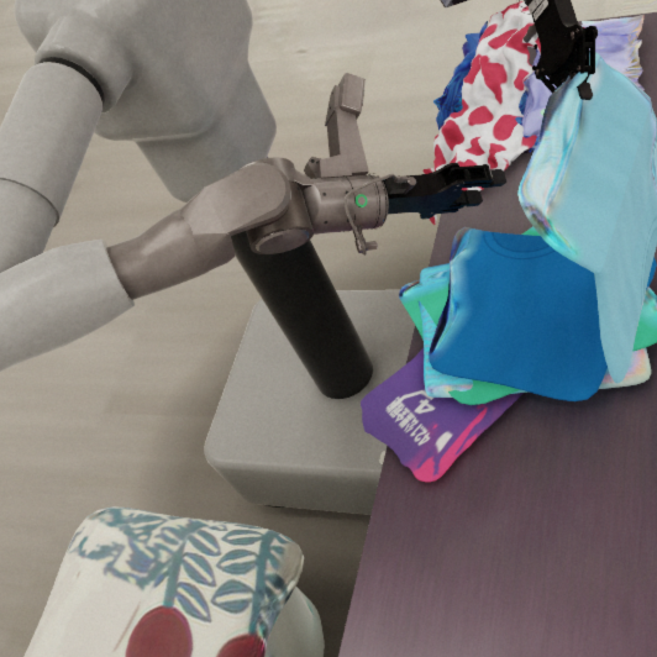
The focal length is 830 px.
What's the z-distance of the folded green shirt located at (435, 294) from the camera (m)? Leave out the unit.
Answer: 1.34
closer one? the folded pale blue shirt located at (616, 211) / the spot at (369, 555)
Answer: folded pale blue shirt located at (616, 211)
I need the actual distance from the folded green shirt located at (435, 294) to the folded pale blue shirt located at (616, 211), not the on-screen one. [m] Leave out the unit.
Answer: 0.44
